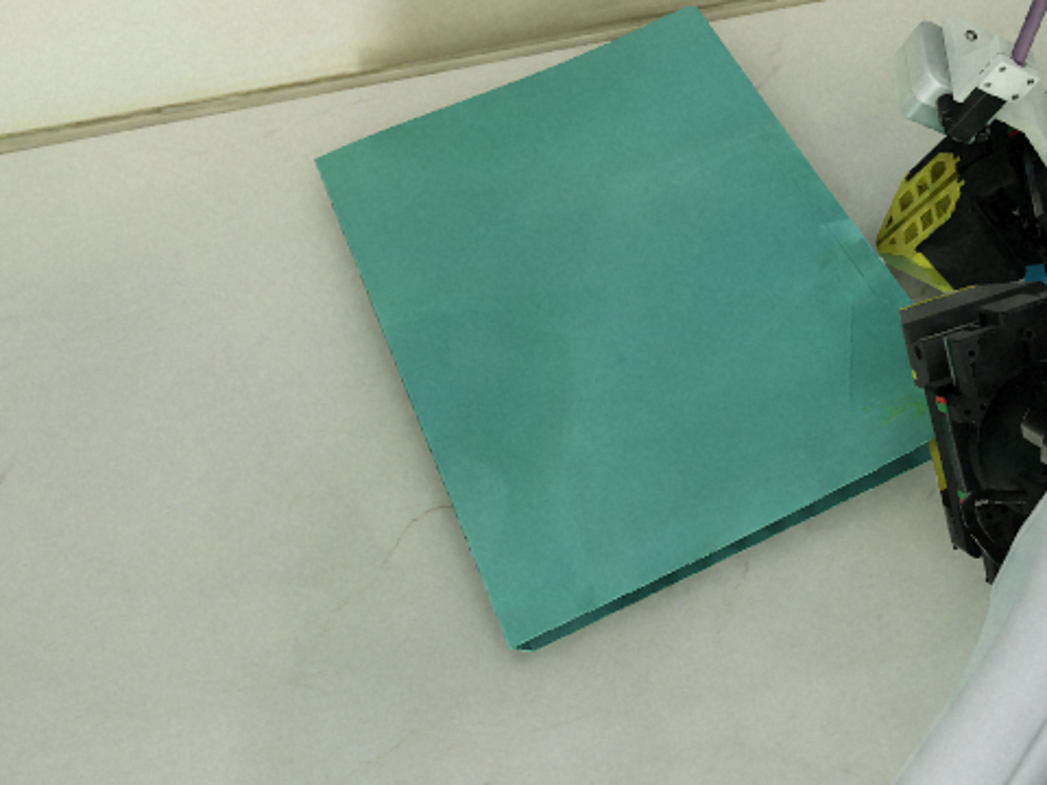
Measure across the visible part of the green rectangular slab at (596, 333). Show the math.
Actual span ≈ 23.7 cm
Opposite edges: (412, 409), (857, 228)
Apparent span = √((857 − 412)² + (409 − 228)²) = 480 px
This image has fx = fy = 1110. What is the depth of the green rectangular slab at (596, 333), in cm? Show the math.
Distance from the camera = focal length × actual span / apparent span = 1110 × 23.7 / 480 = 54.8 cm
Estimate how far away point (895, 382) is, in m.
0.513
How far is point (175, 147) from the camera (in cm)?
66.2
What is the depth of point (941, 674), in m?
0.481
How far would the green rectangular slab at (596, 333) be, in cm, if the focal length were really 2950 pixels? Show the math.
Distance from the camera = focal length × actual span / apparent span = 2950 × 23.7 / 480 = 145.7 cm
